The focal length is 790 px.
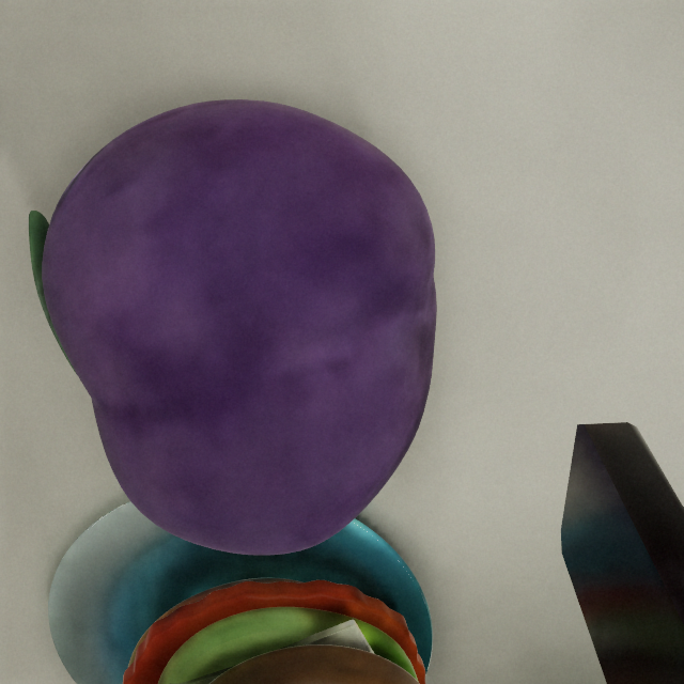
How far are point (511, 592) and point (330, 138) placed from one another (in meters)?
0.149

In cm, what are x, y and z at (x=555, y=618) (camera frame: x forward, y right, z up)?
(22.8, 6.1, -7.9)

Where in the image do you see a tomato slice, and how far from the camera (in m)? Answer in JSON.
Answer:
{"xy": [173, 631], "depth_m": 0.193}

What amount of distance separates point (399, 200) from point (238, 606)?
11.3 centimetres

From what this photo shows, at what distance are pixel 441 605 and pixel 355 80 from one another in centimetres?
14.6

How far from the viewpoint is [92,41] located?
6.18 inches

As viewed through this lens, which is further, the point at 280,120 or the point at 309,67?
the point at 309,67

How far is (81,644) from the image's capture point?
22.7cm

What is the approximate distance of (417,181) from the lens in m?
0.170

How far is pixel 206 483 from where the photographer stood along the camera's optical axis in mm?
127

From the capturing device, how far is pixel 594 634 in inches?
3.64

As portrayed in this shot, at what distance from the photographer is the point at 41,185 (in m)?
0.170

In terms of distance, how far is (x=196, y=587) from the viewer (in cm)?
22.0

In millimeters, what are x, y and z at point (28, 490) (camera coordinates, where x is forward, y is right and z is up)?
(207, -82, -39)

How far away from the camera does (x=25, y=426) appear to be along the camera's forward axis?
198 millimetres

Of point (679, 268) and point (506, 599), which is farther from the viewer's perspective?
point (506, 599)

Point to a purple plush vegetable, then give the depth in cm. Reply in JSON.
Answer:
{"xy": [210, 389], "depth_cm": 12.1}

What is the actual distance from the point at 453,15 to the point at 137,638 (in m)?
0.185

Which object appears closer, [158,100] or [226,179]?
[226,179]
